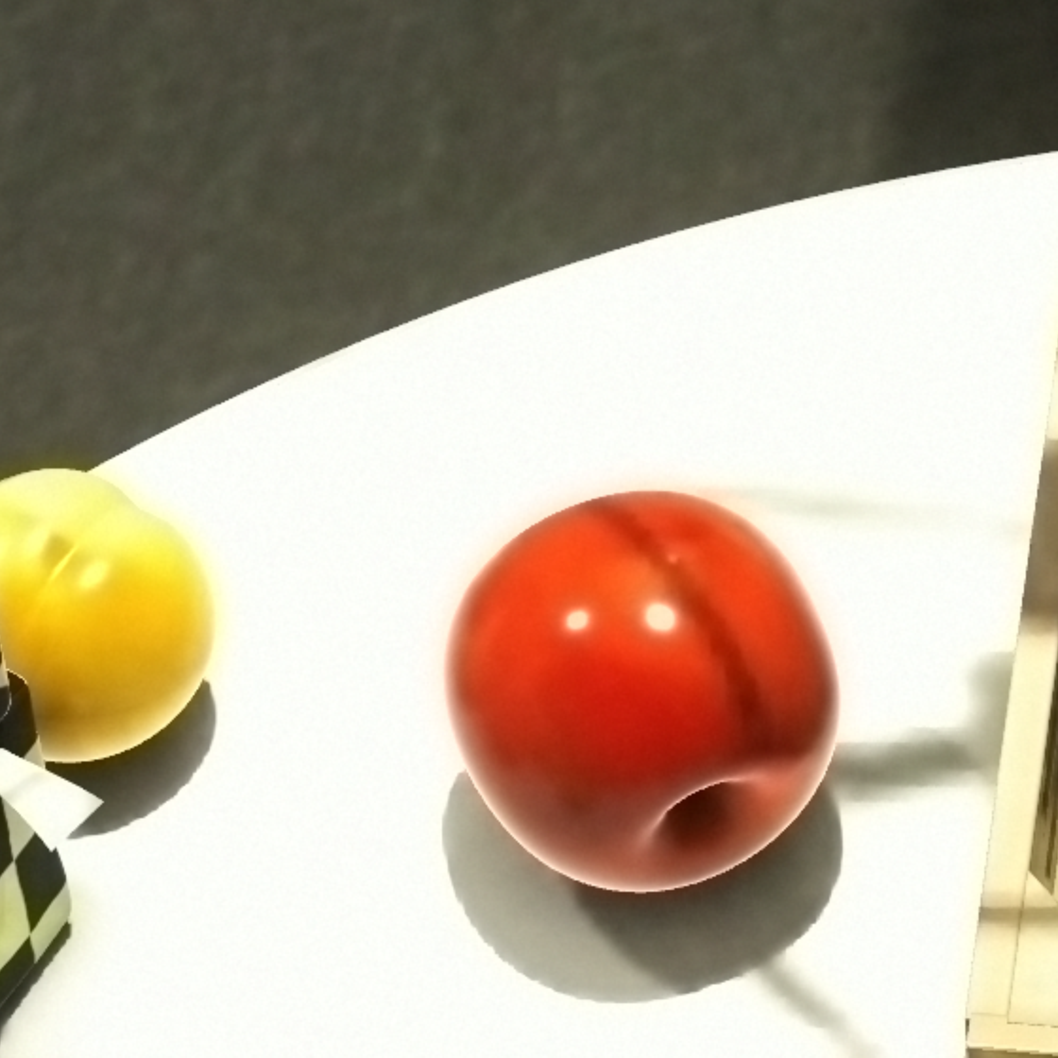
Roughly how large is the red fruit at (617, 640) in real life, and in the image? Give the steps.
True span: about 8.0 cm
Endpoints: (554, 514), (731, 868)
Apparent span = sqrt((731 - 554)^2 + (868 - 514)^2) = 396 px
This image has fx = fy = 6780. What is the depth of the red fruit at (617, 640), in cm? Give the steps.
Depth = focal length * true span / apparent span = 6780 * 8.0 / 396 = 137.0 cm
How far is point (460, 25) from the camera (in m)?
2.556
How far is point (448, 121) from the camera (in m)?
2.523
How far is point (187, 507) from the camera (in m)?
1.452
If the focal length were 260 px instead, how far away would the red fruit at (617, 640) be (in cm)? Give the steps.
Depth = focal length * true span / apparent span = 260 * 8.0 / 396 = 5.3 cm
